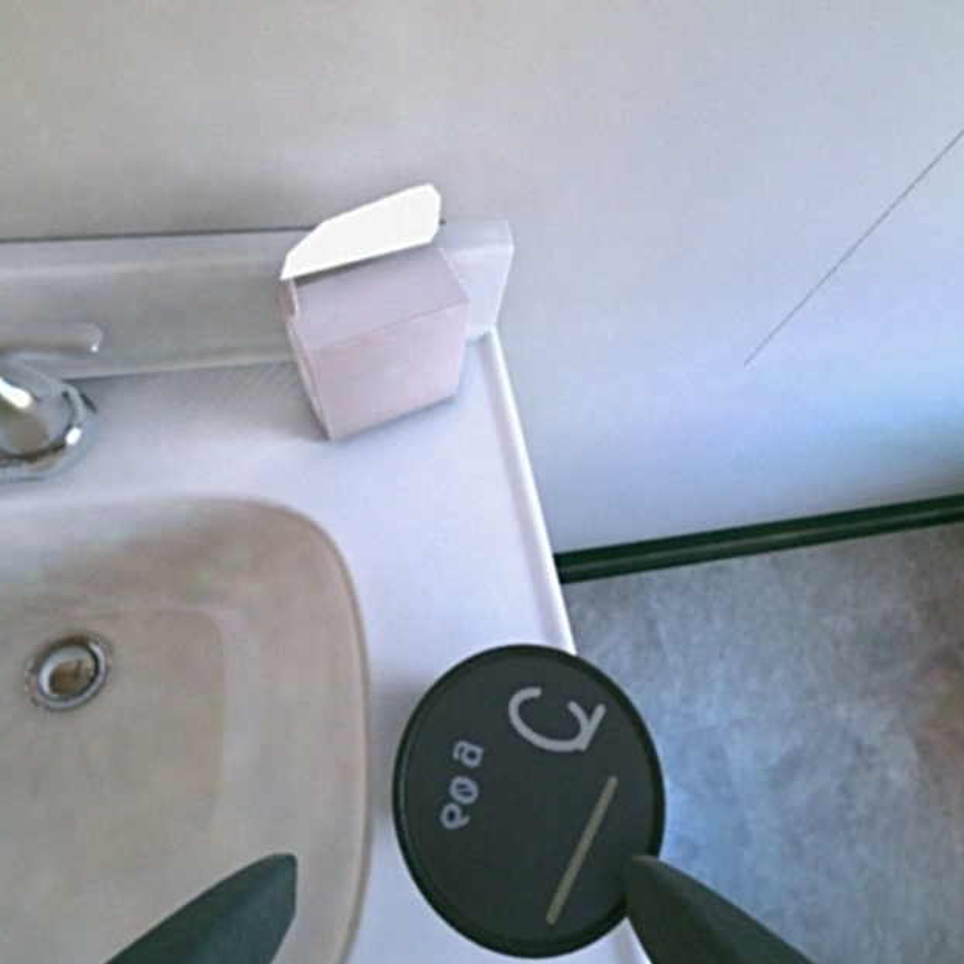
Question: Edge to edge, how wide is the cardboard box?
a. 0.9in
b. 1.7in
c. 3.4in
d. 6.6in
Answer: c

